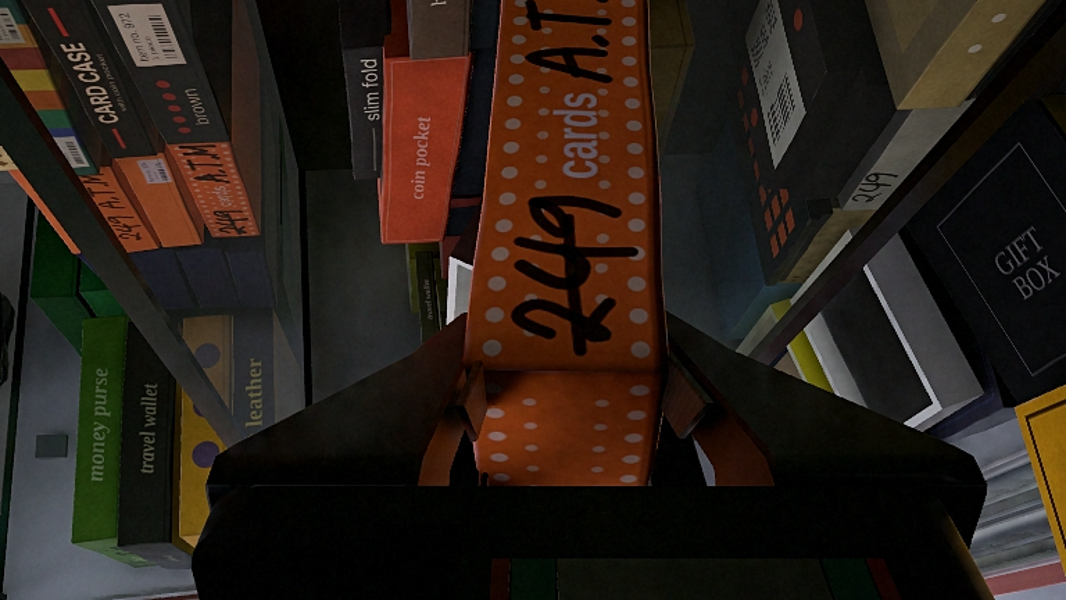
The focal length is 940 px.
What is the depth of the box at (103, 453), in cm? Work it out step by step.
Physical size ≈ 14.8 cm
Edges: (89, 318), (114, 559)
Apparent size = √((114 - 89)² + (559 - 318)²) = 242 px
Distance = focal length · physical size / apparent size = 940 · 14.8 / 242 = 57.5 cm
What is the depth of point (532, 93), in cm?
16.2
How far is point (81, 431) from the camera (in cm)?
55.0
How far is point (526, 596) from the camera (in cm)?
7.6
